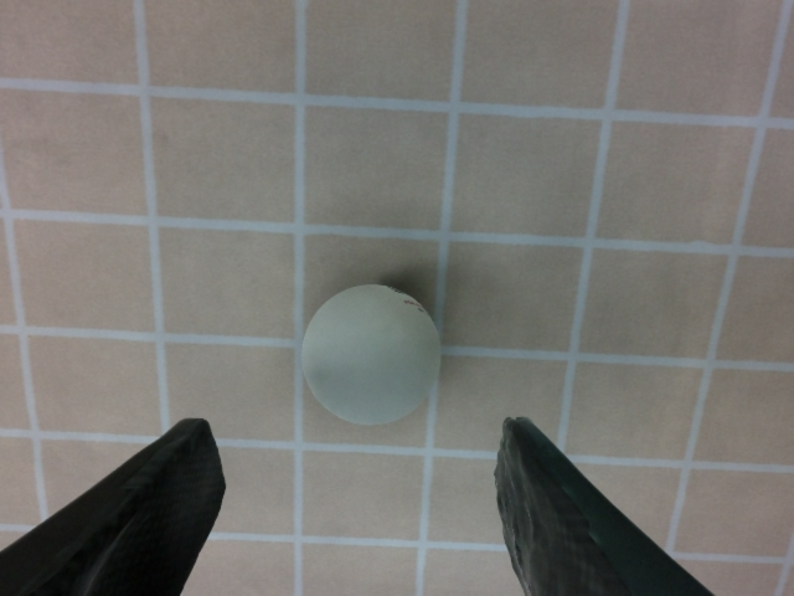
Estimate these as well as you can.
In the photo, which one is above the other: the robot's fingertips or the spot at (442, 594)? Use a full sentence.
The robot's fingertips appear above the spot at (442, 594) in the photo.
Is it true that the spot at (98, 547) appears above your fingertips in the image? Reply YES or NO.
NO.
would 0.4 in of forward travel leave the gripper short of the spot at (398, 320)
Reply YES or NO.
YES.
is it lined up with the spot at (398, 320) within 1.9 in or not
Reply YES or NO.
YES.
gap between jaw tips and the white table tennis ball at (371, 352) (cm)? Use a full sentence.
Distance from the claw tips to the white table tennis ball at (371, 352) is estimated at 2.2 cm.
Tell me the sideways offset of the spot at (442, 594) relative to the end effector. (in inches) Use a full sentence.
The horizontal offset in the image from the tool tip to the spot at (442, 594) is 1.0 in right.
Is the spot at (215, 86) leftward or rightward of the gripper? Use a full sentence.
To center on the spot at (215, 86), the arm must translate left.
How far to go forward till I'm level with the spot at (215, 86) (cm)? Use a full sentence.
The remaining forward travel before the fingers are even with the spot at (215, 86) is 6.9 cm.
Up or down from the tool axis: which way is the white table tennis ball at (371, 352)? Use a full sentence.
To aim directly at the white table tennis ball at (371, 352), the end effector must shift, in its own frame, up.
